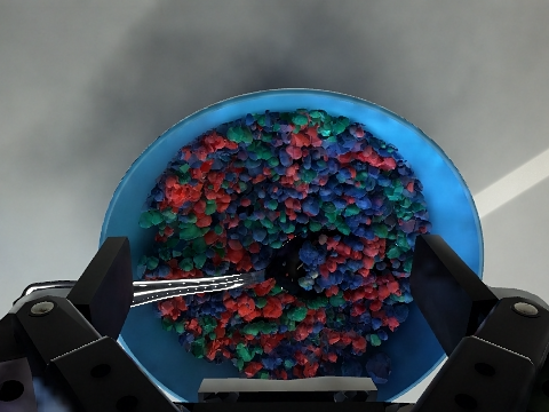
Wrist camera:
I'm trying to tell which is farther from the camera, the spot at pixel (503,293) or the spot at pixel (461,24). The spot at pixel (461,24).
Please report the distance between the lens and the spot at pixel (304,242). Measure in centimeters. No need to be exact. 25 centimeters.
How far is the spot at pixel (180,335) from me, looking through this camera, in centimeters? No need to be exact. 26 centimeters.
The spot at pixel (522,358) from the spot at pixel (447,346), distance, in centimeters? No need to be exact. 4 centimeters.
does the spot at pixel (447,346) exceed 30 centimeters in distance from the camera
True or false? False.
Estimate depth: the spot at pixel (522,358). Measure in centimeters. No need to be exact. 8 centimeters.
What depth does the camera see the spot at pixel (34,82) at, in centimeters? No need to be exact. 24 centimeters.
